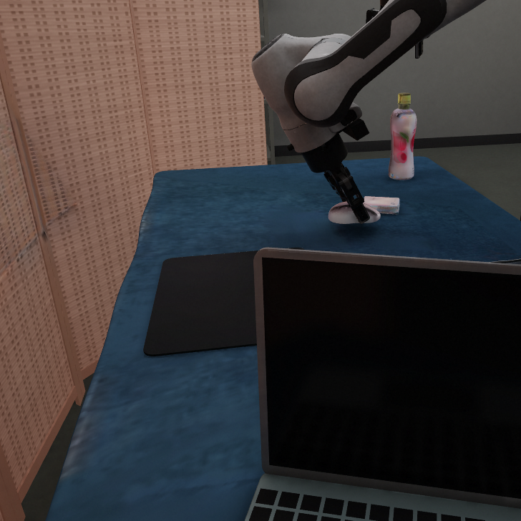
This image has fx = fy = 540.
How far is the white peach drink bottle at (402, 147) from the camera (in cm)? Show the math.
Real size ~ 18.3 cm
Edge pixels: (401, 180), (404, 103)
Size in pixels = sqrt((404 - 401)**2 + (180 - 103)**2) = 77 px
Distance = focal length * real size / size in pixels = 540 * 18.3 / 77 = 128.3 cm
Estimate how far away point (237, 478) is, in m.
0.489
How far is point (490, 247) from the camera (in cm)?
96.2
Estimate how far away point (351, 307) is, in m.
0.409
